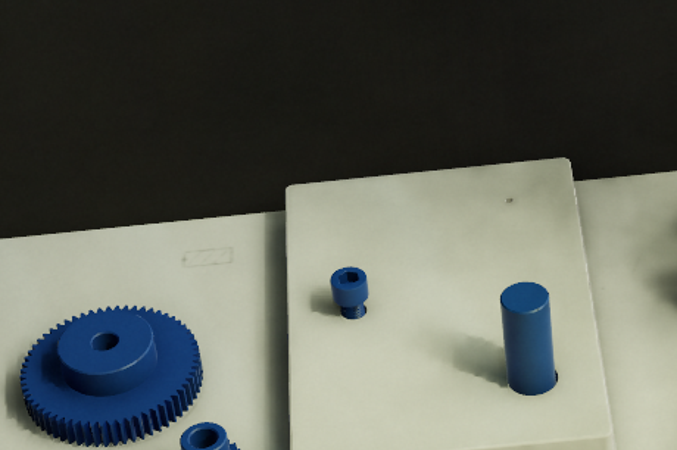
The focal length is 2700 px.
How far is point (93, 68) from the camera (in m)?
1.098
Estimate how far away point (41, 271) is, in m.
0.988
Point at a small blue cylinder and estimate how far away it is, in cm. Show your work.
Position in the image: (530, 302)
Edge pixels: (523, 282), (532, 395)
Size in pixels = sqrt((532 - 523)^2 + (395 - 282)^2) = 113 px
True size ≈ 3.9 cm
Distance = focal length * true size / size in pixels = 2700 * 3.9 / 113 = 93.2 cm
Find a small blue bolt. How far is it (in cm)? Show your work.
Position in the image: (349, 287)
Edge pixels: (346, 267), (354, 318)
Size in pixels = sqrt((354 - 346)^2 + (318 - 267)^2) = 52 px
True size ≈ 1.8 cm
Distance = focal length * true size / size in pixels = 2700 * 1.8 / 52 = 93.5 cm
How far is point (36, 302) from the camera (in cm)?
97.4
